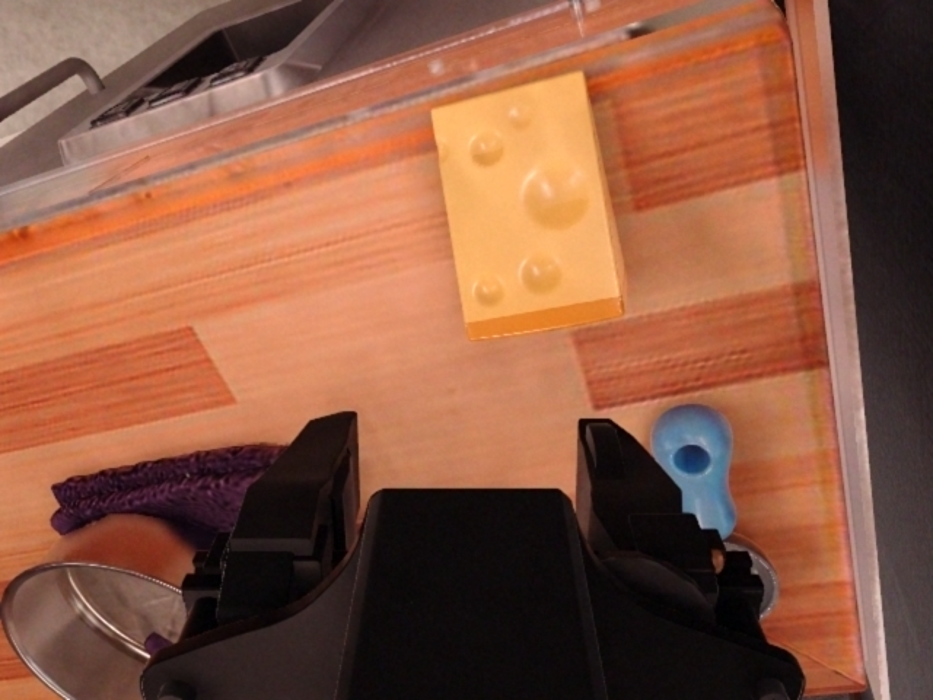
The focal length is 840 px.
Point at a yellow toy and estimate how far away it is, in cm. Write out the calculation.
Position in the image: (541, 155)
Edges: (503, 89), (551, 330)
Size in pixels = sqrt((551 - 503)**2 + (330 - 89)**2) = 246 px
True size ~ 5.9 cm
Depth = focal length * true size / size in pixels = 840 * 5.9 / 246 = 20.1 cm
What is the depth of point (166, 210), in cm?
23.4
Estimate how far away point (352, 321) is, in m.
0.248
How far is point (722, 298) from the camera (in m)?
0.230
